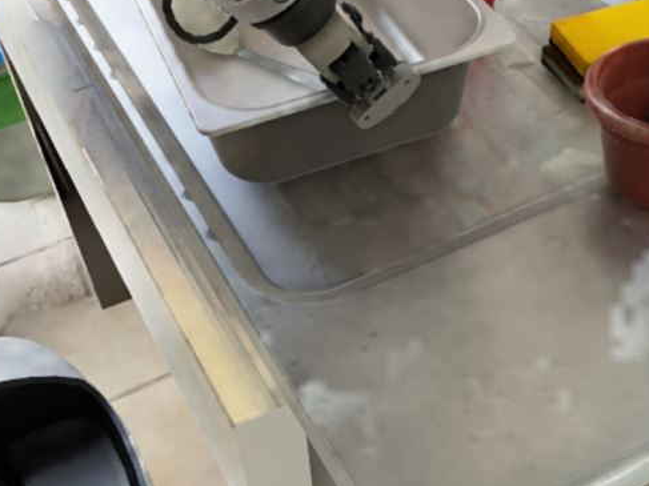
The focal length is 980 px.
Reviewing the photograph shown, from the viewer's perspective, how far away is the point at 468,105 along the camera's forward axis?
910 mm

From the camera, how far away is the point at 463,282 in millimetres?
745

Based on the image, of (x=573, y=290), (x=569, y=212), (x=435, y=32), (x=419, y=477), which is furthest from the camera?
(x=435, y=32)

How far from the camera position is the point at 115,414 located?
1477mm

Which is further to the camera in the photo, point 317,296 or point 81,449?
point 81,449

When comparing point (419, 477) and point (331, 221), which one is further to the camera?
point (331, 221)

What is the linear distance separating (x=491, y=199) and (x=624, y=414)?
0.23 metres

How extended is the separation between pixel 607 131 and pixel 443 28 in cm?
19.2

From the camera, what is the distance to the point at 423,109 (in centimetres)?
81.3

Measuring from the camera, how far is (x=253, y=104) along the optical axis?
0.90 meters

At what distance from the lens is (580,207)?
795 mm

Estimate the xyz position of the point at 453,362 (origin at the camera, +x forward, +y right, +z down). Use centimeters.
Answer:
(69.2, 9.1, 8.4)

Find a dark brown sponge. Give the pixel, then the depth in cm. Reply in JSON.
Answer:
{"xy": [551, 57], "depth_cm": 92.6}

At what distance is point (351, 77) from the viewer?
69.2 cm

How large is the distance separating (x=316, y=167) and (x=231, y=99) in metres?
0.14

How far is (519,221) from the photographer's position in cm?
78.7

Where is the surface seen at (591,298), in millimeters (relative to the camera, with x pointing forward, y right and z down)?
(727, 196, 41)

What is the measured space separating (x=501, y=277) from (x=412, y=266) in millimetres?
68
